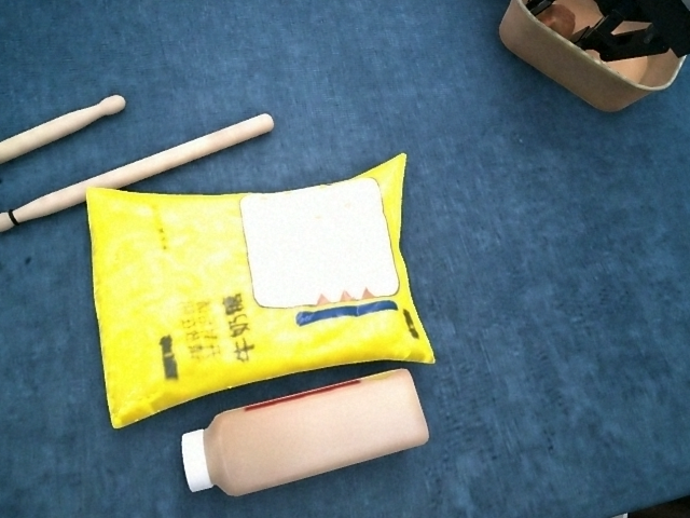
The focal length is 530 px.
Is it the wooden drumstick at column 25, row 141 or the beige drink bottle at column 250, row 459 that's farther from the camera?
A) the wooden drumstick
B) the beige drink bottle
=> A) the wooden drumstick
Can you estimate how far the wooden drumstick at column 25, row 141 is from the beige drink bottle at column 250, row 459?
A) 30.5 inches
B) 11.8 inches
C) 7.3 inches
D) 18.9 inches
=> B) 11.8 inches
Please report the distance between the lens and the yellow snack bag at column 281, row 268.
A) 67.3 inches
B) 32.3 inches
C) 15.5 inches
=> C) 15.5 inches
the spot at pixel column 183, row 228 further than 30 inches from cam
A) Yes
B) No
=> B) No
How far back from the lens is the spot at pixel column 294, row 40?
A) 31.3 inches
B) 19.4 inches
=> B) 19.4 inches
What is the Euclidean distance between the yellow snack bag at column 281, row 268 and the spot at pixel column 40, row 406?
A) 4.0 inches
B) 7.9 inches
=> B) 7.9 inches
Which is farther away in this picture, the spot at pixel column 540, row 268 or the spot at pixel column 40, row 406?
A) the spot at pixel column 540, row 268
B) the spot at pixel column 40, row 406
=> A) the spot at pixel column 540, row 268
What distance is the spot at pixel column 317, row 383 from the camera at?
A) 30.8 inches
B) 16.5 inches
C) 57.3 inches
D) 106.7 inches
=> B) 16.5 inches
